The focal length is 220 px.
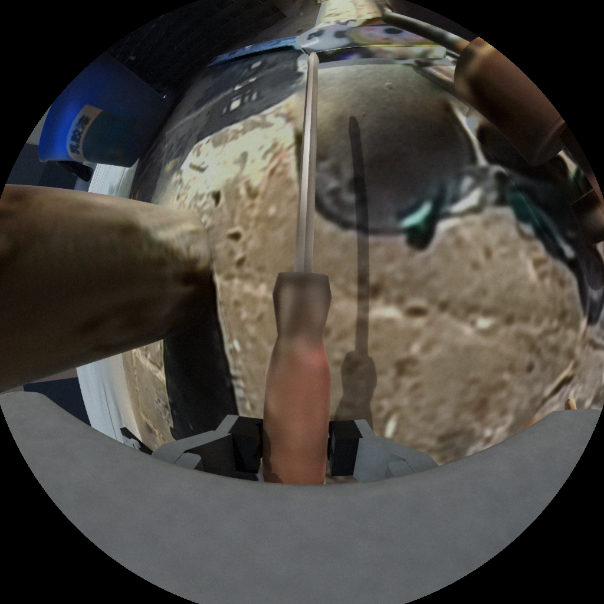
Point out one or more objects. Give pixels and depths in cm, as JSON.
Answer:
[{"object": "brown handled screwdriver", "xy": [296, 361], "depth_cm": 6.8}, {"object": "black plastic crate", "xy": [163, 95], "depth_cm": 33.1}, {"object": "blue plastic bucket", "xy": [126, 131], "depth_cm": 24.7}]

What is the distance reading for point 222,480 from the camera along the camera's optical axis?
0.031 m

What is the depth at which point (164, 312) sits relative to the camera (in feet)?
0.451

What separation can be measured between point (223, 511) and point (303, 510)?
13mm

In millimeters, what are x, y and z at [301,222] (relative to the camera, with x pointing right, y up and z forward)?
(0, 28, 75)

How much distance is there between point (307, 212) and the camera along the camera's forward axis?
0.243 ft

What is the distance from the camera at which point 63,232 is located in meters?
0.061

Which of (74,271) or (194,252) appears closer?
(74,271)

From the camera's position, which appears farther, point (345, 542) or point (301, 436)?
point (301, 436)

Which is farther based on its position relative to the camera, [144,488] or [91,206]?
[91,206]

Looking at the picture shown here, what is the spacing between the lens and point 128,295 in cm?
10.4

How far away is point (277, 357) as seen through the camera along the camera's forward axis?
2.79 inches

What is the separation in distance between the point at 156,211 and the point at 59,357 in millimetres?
123

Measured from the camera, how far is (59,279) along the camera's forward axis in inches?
2.36

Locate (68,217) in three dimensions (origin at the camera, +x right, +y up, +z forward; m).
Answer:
(-0.125, 0.045, 0.063)

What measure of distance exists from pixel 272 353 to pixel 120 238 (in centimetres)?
11.5

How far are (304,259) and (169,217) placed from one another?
5.30 inches

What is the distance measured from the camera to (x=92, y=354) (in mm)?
92
